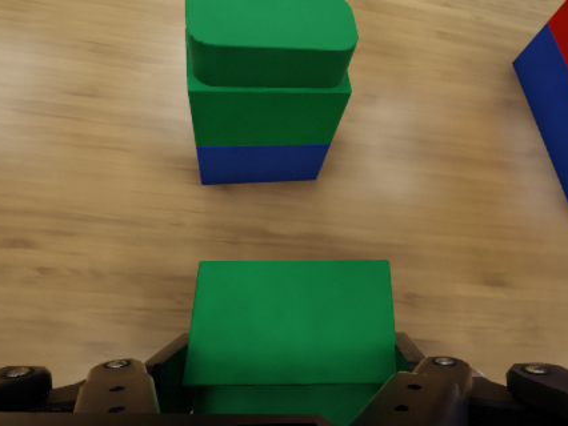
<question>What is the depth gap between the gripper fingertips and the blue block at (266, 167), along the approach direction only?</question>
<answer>6.0 cm or so.</answer>
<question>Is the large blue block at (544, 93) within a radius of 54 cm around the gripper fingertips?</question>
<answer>yes</answer>
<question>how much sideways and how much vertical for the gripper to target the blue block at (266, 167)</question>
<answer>It needs 2.0 cm to the left and 7.9 cm up.</answer>
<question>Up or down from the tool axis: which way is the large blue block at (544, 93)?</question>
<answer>In gripper coordinates, pointing straight at the large blue block at (544, 93) requires the gripper to move up.</answer>
